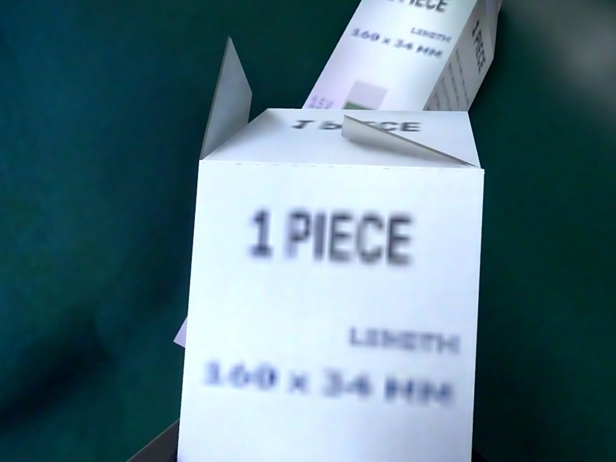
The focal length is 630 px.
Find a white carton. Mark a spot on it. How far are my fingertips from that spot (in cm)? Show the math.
Where the fingertips would meet: pixel (316, 450), depth ≈ 11.2 cm
White carton: pixel (357, 258), depth ≈ 8.9 cm
Ahead = object depth - fingertip depth = 8.9 - 11.2 = -2.3 cm
Right of the fingertips ≈ 0.6 cm
Down from the fingertips ≈ -3.5 cm
Distance = √(ahead² + right² + down²) = √((-2.3)² + 0.6² + (-3.5)²) = 4.2 cm
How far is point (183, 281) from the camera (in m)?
0.263
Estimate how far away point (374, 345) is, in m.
0.088
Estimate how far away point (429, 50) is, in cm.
22.6
